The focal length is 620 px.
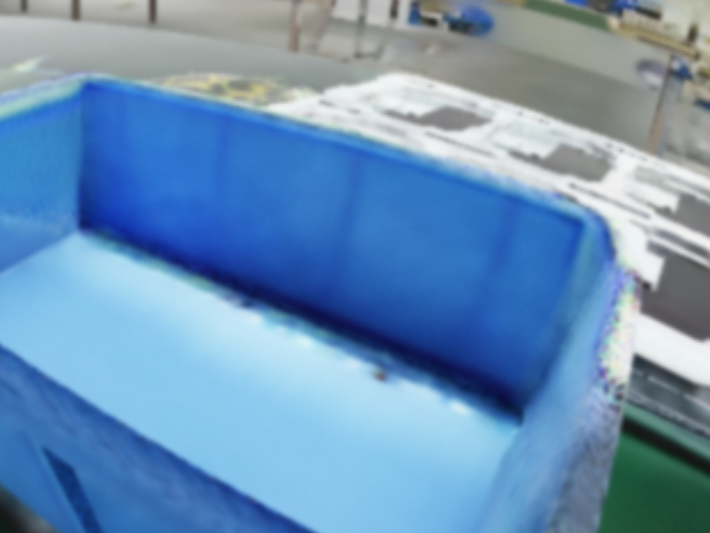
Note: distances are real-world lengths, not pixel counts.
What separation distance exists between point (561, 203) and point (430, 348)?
0.195 ft

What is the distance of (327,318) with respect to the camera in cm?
19.8

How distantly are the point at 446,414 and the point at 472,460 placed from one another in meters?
0.018

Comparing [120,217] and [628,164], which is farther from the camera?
[628,164]

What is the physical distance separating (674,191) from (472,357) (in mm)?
284

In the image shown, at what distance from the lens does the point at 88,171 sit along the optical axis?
0.225m

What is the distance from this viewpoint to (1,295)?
0.190 m

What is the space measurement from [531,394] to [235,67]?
42.2 centimetres

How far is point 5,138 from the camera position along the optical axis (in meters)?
0.190

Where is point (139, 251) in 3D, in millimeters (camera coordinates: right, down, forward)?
(-82, -7, 225)

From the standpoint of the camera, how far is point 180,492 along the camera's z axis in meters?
0.063

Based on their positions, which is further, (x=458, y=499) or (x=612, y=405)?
(x=458, y=499)

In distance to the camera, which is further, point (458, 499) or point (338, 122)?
point (338, 122)

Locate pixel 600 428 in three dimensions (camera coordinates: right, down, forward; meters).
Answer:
(0.036, 0.022, 0.083)

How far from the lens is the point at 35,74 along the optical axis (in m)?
0.457

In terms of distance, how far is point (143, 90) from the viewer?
203 millimetres

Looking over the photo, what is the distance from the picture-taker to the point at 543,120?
0.437 metres
